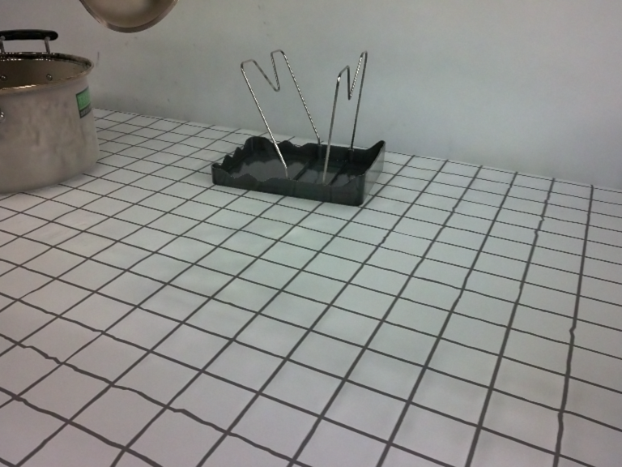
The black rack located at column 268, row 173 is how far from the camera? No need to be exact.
74 cm
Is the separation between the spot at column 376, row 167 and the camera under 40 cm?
No
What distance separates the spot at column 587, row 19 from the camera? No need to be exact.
67 cm
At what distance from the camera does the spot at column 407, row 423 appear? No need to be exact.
37 cm
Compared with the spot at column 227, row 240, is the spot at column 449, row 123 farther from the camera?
Yes
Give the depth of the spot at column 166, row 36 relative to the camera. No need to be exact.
89 cm
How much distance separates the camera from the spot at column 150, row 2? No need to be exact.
67 cm
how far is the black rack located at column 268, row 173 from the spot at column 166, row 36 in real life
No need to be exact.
33 cm
